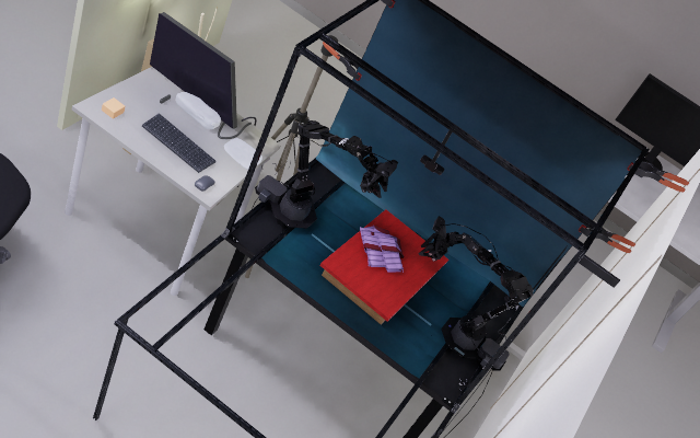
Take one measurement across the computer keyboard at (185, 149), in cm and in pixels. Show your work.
Actual size ~ 36.2 cm
Edges: (149, 119), (208, 167)
Apparent size = sqrt((208 - 149)**2 + (167 - 119)**2) = 76 px
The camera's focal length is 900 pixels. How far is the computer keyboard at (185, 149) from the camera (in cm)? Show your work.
Distance = focal length * actual size / apparent size = 900 * 36.2 / 76 = 428.7 cm
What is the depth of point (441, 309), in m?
3.922
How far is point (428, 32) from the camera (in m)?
3.653
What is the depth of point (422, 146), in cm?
394.6
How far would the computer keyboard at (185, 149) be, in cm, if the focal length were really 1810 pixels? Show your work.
Distance = focal length * actual size / apparent size = 1810 * 36.2 / 76 = 862.1 cm
